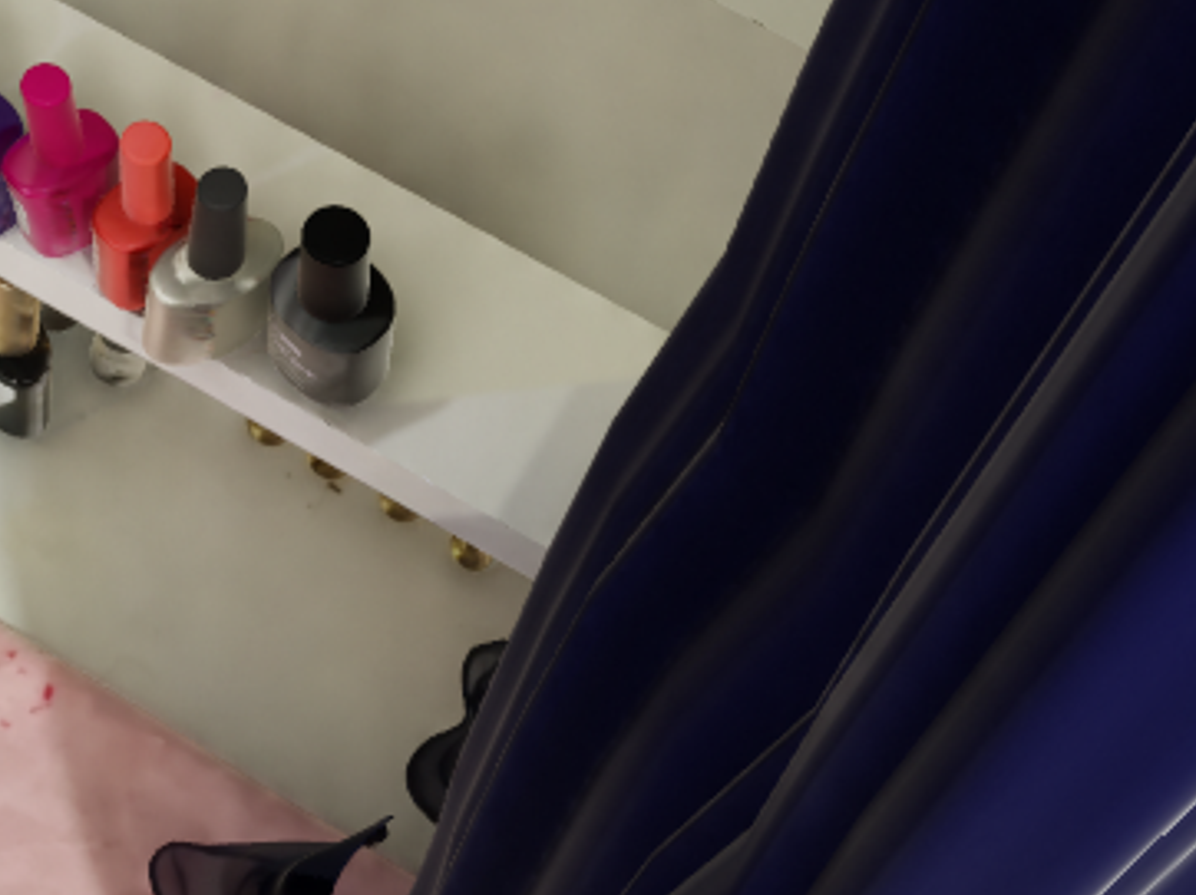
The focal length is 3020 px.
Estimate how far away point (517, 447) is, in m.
0.744
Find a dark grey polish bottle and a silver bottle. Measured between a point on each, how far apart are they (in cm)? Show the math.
Dark grey polish bottle: at (355, 351), depth ≈ 71.3 cm
Silver bottle: at (199, 312), depth ≈ 72.2 cm
Difference in the image plane ≈ 3.8 cm
Depth difference = 72.2 − 71.3 = 0.9 cm
Distance = √(difference in the image plane² + depth difference²) = √(3.8² + 0.9²) = 3.9 cm
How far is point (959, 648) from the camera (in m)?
0.309
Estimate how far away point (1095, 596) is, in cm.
27.1
